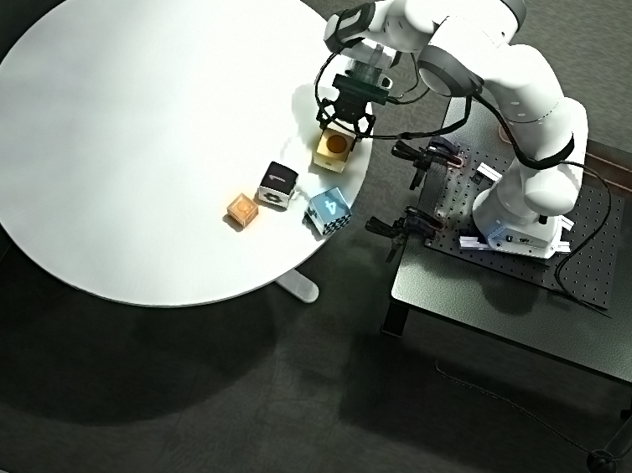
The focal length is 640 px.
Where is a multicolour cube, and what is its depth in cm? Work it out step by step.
Pixel: (333, 157)
Edges: (327, 168), (340, 132)
Size in pixels = sqrt((340 - 327)**2 + (168 - 132)**2) = 38 px
True size ~ 9.8 cm
Depth = focal length * true size / size in pixels = 640 * 9.8 / 38 = 165.1 cm
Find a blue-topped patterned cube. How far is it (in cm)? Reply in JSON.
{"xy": [319, 210], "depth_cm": 151.7}
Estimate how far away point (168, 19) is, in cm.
179.7
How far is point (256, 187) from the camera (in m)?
1.612
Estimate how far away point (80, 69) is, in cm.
169.5
